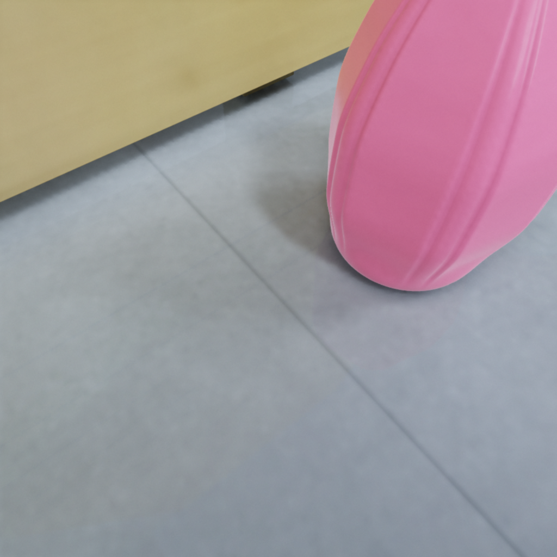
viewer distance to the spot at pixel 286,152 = 0.238 meters.
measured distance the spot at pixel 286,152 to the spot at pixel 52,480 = 0.192 meters.
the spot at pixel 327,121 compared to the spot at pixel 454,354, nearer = The spot at pixel 454,354.
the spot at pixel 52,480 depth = 0.148 meters.
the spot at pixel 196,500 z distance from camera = 0.144 meters.
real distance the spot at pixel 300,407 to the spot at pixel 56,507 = 0.093 meters.
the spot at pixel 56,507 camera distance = 0.143 meters.
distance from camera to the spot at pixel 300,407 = 0.161 meters.
